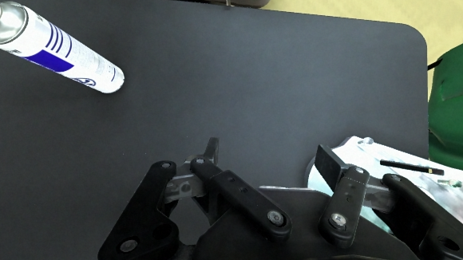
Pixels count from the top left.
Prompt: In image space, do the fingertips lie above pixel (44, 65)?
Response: No.

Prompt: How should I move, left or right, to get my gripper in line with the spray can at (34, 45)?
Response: Left.

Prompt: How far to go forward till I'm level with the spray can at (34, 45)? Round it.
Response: 10 centimeters.

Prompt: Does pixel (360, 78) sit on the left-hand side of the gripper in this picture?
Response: No.

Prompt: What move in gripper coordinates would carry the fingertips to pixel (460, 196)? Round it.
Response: Right 33 centimeters; down 13 centimeters; forward 7 centimeters.

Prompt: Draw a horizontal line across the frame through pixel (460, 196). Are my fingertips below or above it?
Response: Above.

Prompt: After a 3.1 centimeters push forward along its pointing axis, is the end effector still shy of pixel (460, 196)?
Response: Yes.

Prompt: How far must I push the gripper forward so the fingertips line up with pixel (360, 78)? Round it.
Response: 20 centimeters.

